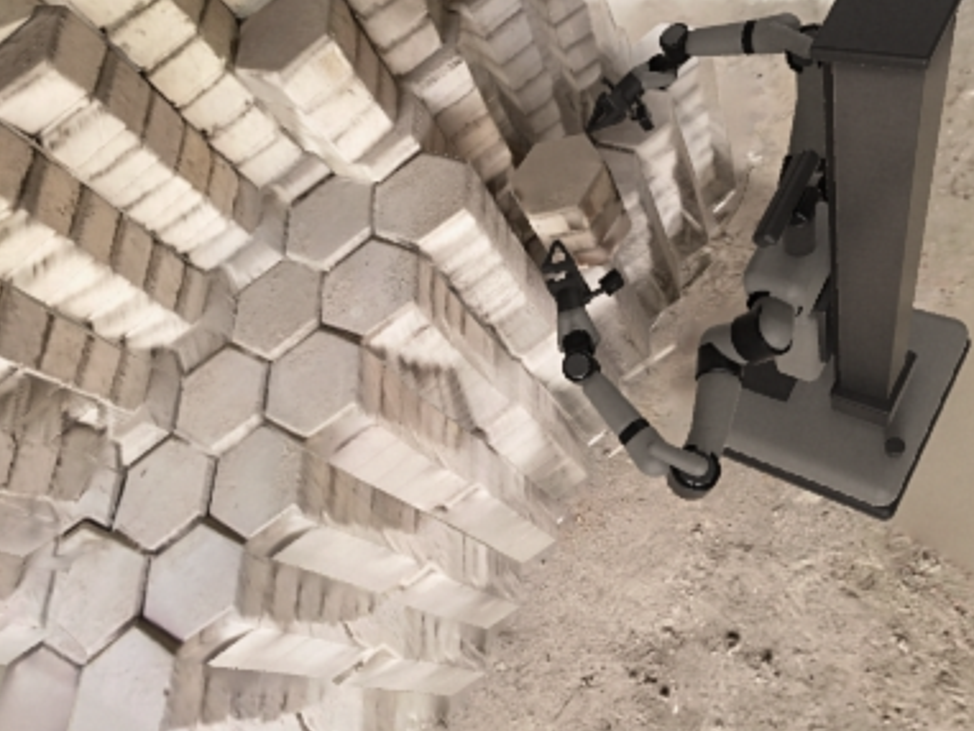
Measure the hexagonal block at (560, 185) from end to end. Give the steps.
Actual size ≈ 19.7 cm
Opposite edges: (521, 210), (603, 160)
Size in pixels = √((603 − 521)² + (210 − 160)²) = 96 px
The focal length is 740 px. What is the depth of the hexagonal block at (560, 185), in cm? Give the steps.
Distance = focal length × actual size ÷ size in pixels = 740 × 19.7 ÷ 96 = 151.9 cm
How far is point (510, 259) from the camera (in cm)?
150.2
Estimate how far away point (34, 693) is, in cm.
128.1
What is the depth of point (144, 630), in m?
1.236
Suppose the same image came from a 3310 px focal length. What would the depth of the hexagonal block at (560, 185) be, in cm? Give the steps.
Distance = focal length × actual size ÷ size in pixels = 3310 × 19.7 ÷ 96 = 679.2 cm
